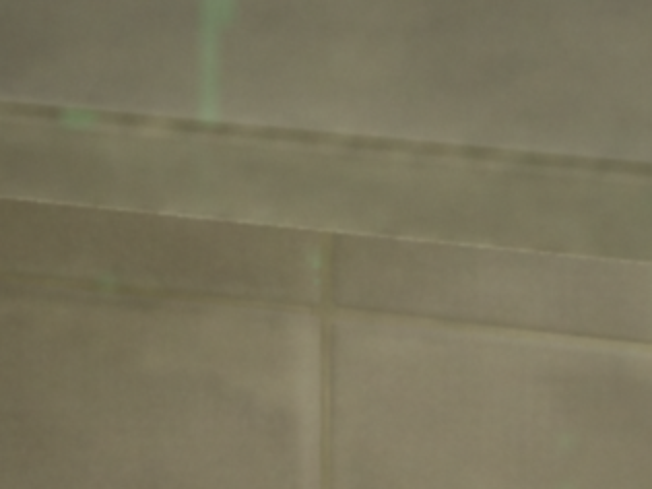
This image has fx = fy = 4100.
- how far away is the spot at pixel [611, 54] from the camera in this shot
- about 445 mm
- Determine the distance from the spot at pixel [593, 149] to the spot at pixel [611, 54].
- about 11 mm
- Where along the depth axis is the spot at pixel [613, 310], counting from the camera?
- about 784 mm
